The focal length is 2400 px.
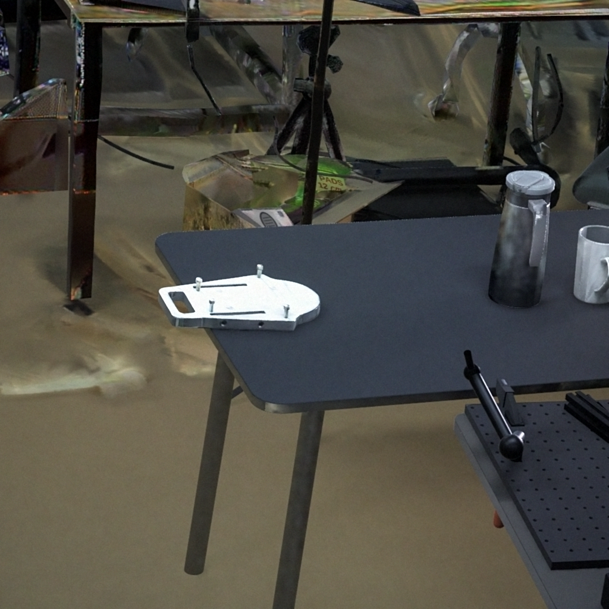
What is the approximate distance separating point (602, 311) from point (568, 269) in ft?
0.591

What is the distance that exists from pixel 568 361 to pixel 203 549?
3.044ft

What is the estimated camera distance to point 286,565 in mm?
4197

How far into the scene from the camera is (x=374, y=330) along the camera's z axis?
4206 millimetres

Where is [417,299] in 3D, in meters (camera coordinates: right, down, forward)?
(0.204, -0.009, 4.337)

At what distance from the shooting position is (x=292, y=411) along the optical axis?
12.930 ft

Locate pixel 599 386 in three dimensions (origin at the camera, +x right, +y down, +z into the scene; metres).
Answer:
(0.507, 0.141, 4.121)

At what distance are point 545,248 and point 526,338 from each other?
0.615 feet

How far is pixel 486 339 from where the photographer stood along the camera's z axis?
4.212 meters

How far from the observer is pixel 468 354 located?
3.744 m

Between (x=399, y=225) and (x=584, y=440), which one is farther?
(x=399, y=225)

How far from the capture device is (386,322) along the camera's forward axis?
4.241 m

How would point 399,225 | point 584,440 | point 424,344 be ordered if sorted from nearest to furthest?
point 584,440, point 424,344, point 399,225

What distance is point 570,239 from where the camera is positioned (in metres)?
4.642

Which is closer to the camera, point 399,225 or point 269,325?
point 269,325

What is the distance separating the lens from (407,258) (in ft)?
14.748

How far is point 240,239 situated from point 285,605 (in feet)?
2.338
